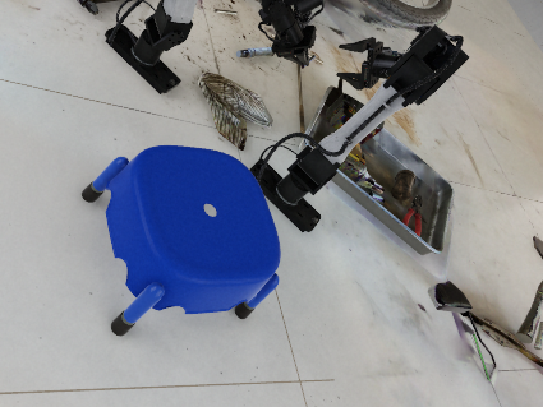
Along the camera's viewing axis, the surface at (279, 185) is 4.1 feet out.
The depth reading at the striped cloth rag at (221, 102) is 4.4 feet.
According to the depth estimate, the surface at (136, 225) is 2.7 feet from the camera.
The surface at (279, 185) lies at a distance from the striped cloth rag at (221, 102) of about 0.9 feet.
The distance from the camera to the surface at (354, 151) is 4.9 feet.
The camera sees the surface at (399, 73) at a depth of 3.6 feet.
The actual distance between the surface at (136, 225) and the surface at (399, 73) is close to 1.9 feet.
